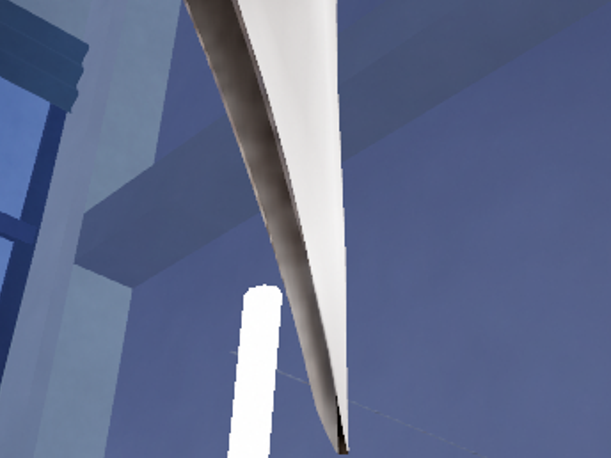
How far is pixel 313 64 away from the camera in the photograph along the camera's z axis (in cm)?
24.7

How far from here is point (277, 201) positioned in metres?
0.234

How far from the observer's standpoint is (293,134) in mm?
216

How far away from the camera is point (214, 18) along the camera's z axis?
0.597 feet

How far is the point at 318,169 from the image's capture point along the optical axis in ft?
0.810

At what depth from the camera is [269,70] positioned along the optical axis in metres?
0.193

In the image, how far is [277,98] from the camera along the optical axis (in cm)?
20.1

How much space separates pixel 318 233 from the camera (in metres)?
0.241
